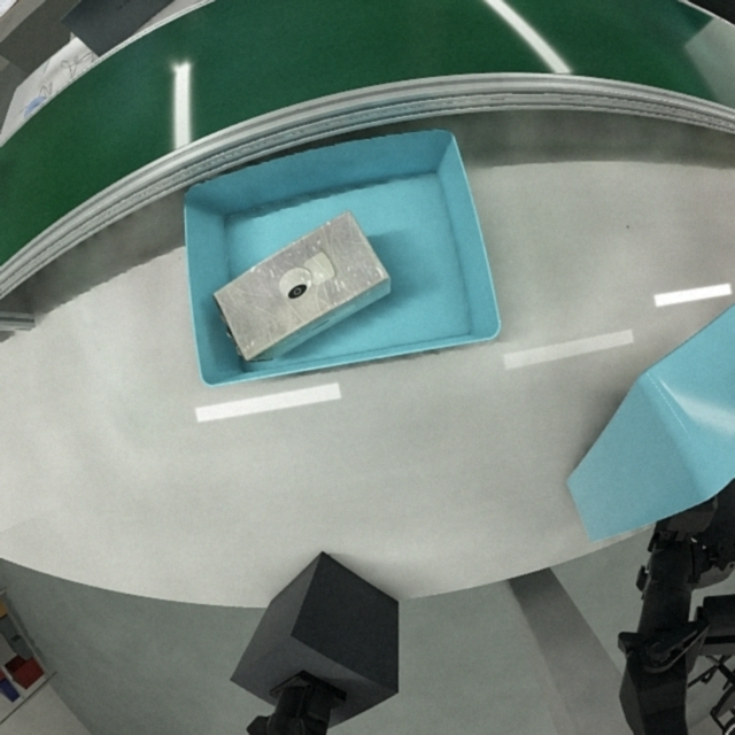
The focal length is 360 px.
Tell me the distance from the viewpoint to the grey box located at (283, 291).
13.6 inches

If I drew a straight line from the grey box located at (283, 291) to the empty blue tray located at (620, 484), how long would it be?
14.6 inches

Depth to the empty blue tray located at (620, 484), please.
9.9 inches

